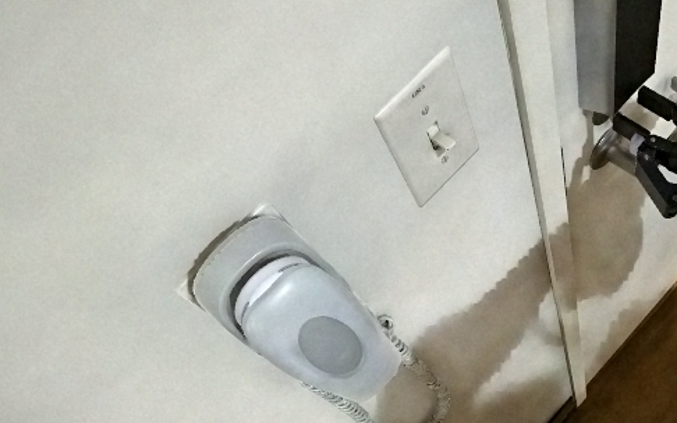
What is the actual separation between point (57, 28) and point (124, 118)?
0.159ft

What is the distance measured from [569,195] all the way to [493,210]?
158 mm

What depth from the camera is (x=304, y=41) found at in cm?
35.0

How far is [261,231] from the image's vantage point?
350 millimetres

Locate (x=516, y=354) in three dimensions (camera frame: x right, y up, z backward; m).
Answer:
(0.257, -0.207, -0.887)

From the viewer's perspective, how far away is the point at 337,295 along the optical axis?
346 mm

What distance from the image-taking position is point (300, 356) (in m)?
0.345

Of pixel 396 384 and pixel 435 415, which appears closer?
pixel 396 384

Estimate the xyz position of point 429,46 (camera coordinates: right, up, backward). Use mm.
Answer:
(60, 104, -412)

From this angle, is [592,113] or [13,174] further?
[592,113]

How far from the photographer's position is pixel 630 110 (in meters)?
0.683

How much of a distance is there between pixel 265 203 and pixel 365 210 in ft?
0.311

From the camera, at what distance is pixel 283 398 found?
0.534 meters

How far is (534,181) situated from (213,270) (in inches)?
14.64

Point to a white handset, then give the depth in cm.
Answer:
[307, 333], 33.9 cm

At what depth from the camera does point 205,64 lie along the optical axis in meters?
0.322

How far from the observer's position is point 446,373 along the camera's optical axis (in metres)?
0.747

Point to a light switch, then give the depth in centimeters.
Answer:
(401,130), 43.3 centimeters
